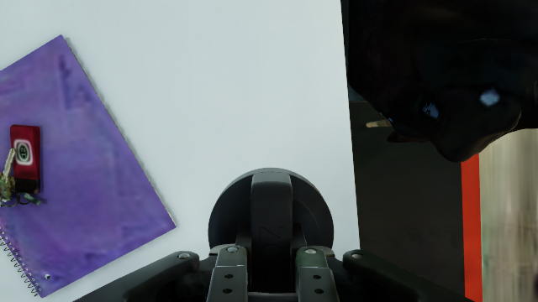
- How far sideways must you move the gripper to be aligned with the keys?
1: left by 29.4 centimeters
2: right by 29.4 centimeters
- 1
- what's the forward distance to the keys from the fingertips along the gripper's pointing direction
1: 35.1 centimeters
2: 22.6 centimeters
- 2
